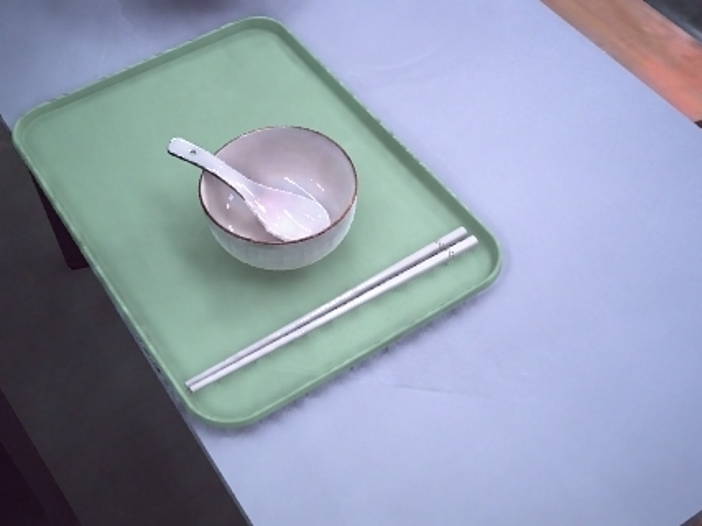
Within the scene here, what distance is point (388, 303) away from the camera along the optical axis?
721 mm

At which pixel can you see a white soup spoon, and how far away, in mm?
(303, 214), 751 mm

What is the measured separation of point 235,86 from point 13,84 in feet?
0.666

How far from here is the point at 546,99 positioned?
33.81 inches

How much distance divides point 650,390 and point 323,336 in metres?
0.233

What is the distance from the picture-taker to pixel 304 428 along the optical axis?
662 millimetres

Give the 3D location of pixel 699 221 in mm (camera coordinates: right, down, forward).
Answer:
(277, -33, 768)

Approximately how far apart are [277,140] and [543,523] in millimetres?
346

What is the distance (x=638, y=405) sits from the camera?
667 millimetres

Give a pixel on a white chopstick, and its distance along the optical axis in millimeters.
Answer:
(447,237), 748 millimeters

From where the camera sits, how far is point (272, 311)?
719 mm

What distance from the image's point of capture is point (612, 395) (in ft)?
2.205

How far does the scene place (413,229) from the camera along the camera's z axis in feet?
2.507

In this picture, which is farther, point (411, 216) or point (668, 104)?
point (668, 104)

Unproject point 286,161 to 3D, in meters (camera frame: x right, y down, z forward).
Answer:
(-0.051, -0.080, 0.768)

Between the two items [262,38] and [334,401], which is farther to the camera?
[262,38]

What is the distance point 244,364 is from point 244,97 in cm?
28.2

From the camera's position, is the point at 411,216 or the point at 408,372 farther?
the point at 411,216

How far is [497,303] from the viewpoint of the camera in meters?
0.723
